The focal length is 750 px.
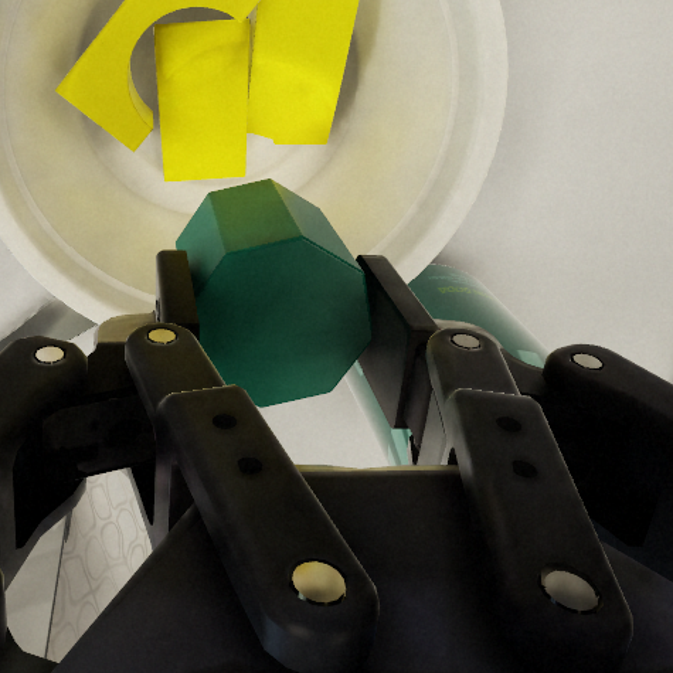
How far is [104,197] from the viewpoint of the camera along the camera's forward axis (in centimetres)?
24.5

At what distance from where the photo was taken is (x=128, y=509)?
30.8cm

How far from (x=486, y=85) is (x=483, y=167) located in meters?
0.024

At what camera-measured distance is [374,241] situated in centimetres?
24.3

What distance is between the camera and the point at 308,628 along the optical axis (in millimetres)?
74

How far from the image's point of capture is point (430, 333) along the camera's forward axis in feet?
0.475

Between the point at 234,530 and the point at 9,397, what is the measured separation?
0.041 meters

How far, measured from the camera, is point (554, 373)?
0.446 feet

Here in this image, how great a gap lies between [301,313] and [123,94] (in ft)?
0.323

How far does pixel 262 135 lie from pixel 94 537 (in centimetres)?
15.6

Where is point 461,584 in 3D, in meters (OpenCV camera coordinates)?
(0.012, 0.026, 0.092)

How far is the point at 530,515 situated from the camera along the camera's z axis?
94 millimetres

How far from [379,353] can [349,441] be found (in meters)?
0.186

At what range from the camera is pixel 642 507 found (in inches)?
5.52

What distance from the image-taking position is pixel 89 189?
0.787ft

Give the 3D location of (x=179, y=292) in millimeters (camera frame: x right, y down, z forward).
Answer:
(-31, -9, 143)

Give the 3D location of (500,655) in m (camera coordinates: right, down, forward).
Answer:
(0.015, 0.031, 0.085)
